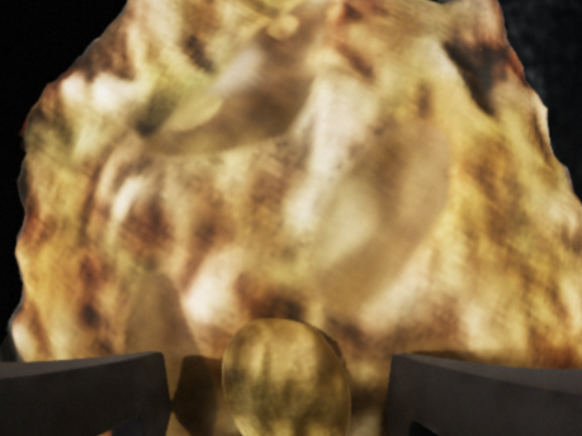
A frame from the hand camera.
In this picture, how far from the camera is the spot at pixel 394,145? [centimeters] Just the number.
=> 7.7
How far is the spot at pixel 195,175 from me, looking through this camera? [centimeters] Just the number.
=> 7.6
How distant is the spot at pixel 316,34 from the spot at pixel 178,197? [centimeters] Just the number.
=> 4.9
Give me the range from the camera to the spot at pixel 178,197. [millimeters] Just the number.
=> 75
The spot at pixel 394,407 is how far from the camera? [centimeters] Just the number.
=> 6.0
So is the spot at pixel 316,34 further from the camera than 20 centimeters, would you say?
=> No
